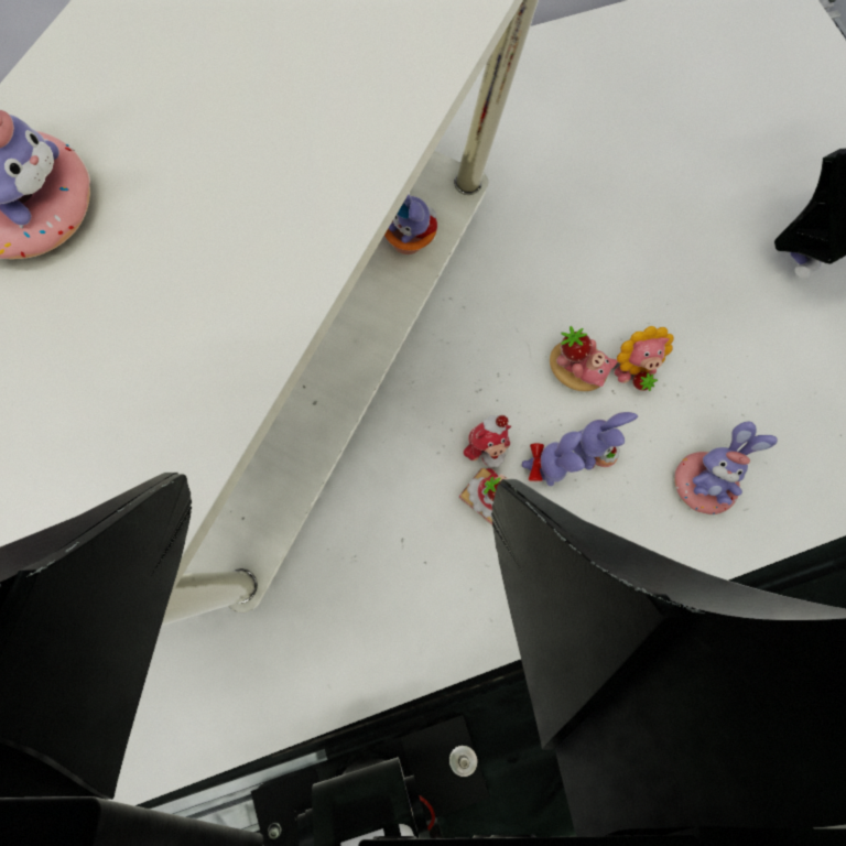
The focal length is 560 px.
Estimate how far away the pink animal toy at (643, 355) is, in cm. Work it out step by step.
True size: about 4.4 cm
Edge pixels: (622, 344), (661, 364)
Size in pixels = sqrt((661 - 622)^2 + (364 - 344)^2) = 44 px
Distance = focal length * true size / size in pixels = 560 * 4.4 / 44 = 56.0 cm
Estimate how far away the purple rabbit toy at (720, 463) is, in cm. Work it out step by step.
True size: about 10.4 cm
Edge pixels: (690, 507), (750, 421)
Size in pixels = sqrt((750 - 690)^2 + (507 - 421)^2) = 105 px
Distance = focal length * true size / size in pixels = 560 * 10.4 / 105 = 55.5 cm
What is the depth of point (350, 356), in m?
0.546
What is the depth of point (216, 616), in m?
0.545
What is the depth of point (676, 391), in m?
0.608
